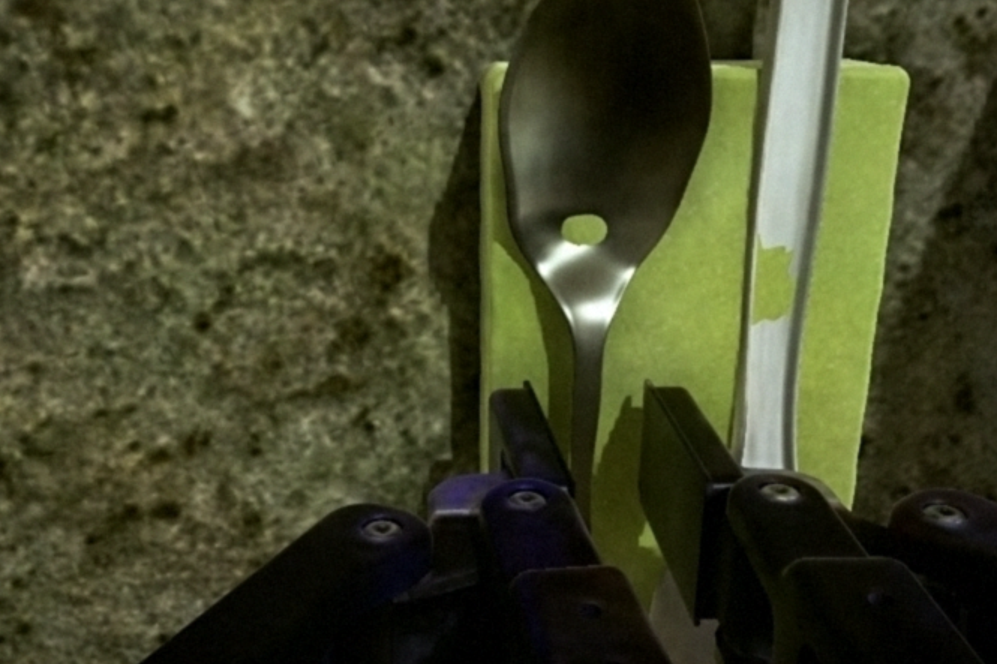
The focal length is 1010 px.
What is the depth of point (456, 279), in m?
0.19
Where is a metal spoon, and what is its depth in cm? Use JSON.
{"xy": [600, 137], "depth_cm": 15.8}
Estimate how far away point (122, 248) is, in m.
0.18
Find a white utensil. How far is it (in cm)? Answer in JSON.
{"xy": [817, 32], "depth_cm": 15.8}
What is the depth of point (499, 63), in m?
0.17
